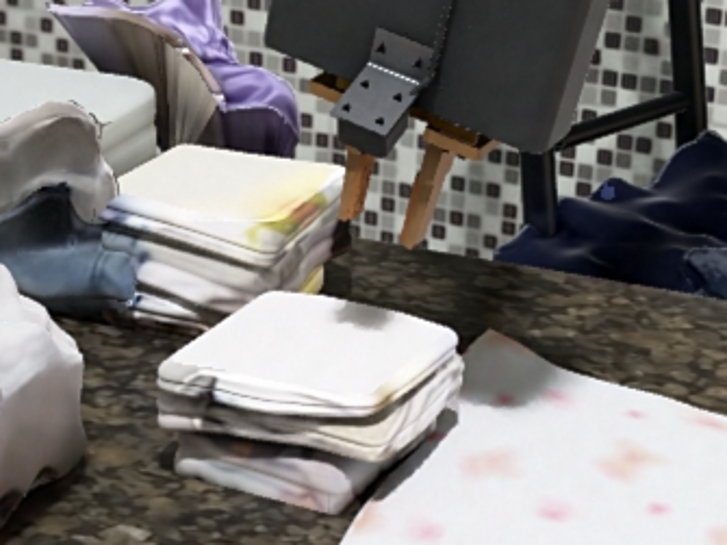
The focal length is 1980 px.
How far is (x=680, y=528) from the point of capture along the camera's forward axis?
863 millimetres

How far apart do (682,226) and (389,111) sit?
21.93 inches

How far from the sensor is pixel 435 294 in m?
1.093

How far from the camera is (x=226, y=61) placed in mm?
1129

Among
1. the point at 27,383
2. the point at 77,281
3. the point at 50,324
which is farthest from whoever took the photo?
the point at 77,281

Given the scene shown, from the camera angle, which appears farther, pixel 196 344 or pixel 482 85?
pixel 196 344

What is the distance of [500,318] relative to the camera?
106.6cm

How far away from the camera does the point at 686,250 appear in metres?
1.274

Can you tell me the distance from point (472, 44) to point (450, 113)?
1.33 inches

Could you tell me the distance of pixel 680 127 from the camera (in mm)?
1474

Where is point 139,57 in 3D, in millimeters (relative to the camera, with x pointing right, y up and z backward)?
(-127, 123, -1139)

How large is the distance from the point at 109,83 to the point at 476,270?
23.0 centimetres

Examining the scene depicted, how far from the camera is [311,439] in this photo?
0.867 metres

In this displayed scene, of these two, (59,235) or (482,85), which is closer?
(482,85)

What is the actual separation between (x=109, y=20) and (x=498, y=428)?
1.148ft

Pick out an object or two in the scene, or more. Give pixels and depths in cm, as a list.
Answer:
- folded white cloth (270,203): 102.1 cm

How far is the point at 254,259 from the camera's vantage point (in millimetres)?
992

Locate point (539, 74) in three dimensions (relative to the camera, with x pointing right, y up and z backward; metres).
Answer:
(0.073, 0.082, -0.822)
